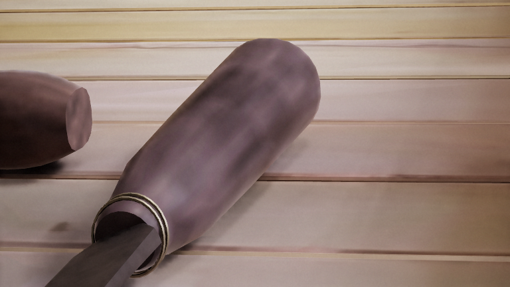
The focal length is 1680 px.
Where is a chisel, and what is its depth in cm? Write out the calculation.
Pixel: (169, 167)
Opposite edges: (146, 142), (223, 214)
Apparent span = √((223 - 146)² + (214 - 142)²) = 105 px
True span ≈ 3.8 cm
Depth = focal length × true span / apparent span = 1680 × 3.8 / 105 = 60.8 cm
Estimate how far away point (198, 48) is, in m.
0.90
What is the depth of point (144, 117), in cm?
77.5
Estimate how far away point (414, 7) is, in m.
0.96
